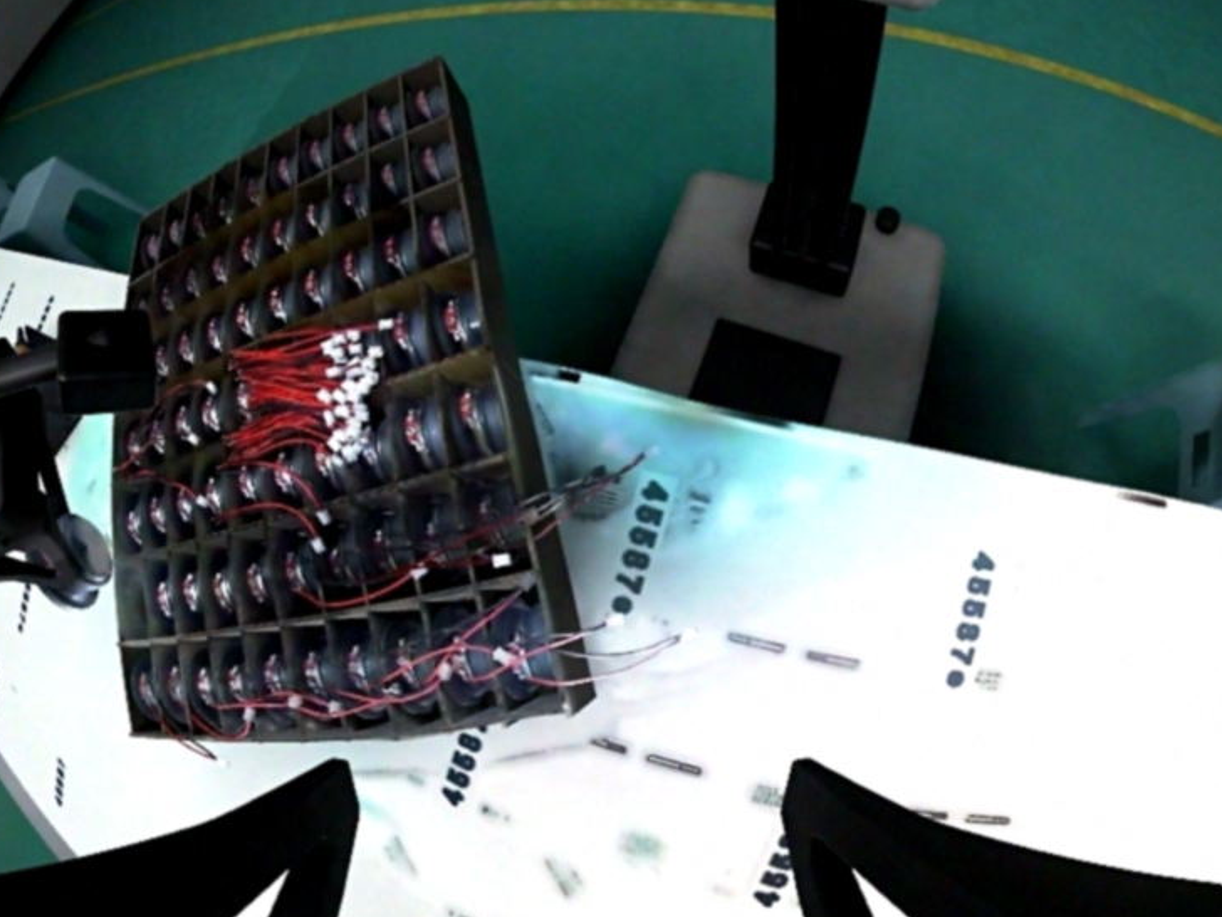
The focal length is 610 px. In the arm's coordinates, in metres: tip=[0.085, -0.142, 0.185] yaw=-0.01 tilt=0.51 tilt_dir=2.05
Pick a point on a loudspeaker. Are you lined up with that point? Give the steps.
Loudspeaker: pixel (467, 672)
Going straight down, the gripper lands at: (680, 653)
Gap right in the image ≈ -0.100 m
Gap up in the image ≈ -0.007 m
Image right, in the arm's axes = (cos(yaw), sin(yaw)) = (cos(-0.01), sin(-0.01)) = (1.000, -0.010)
Image up, in the arm's axes = (-sin(yaw), cos(yaw)) = (0.010, 1.000)
Move = gap right × image right + gap up × image up = -0.100 × (1.000, -0.010) + (-0.007) × (0.010, 1.000) = (-0.100, -0.006) m
Goal = tip + move = (0.085, -0.142) + (-0.100, -0.006) = (-0.015, -0.148) m
Distance to move = √((-0.100)² + (-0.006)²) = 0.100 m
Lined up (within 0.02 m)? 0.100 ≥ 0.02, so no
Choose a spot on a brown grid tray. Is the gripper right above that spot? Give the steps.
Brown grid tray: pixel (465, 192)
Going straight down, the gripper lands at: (680, 653)
Gap right in the image ≈ -0.114 m
Gap up in the image ≈ 0.270 m
Image right, in the arm's axes = (cos(yaw), sin(yaw)) = (cos(-0.01), sin(-0.01)) = (1.000, -0.010)
Image up, in the arm's axes = (-sin(yaw), cos(yaw)) = (0.010, 1.000)
Move = gap right × image right + gap up × image up = -0.114 × (1.000, -0.010) + 0.270 × (0.010, 1.000) = (-0.111, 0.271) m
Goal = tip + move = (0.085, -0.142) + (-0.111, 0.271) = (-0.026, 0.129) m
Distance to move = √((-0.111)² + 0.271²) = 0.293 m
Lined up (within 0.02 m)? 0.293 ≥ 0.02, so no
